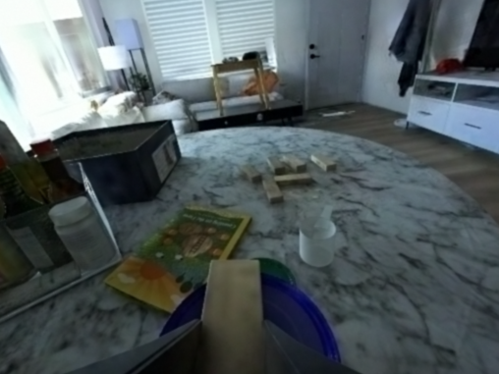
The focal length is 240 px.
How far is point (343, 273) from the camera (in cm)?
29.6
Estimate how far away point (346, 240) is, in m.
0.343
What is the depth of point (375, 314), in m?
0.247
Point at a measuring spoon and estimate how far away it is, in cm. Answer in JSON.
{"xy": [311, 249], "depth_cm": 29.4}
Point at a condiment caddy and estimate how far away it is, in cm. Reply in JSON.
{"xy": [29, 267], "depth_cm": 28.9}
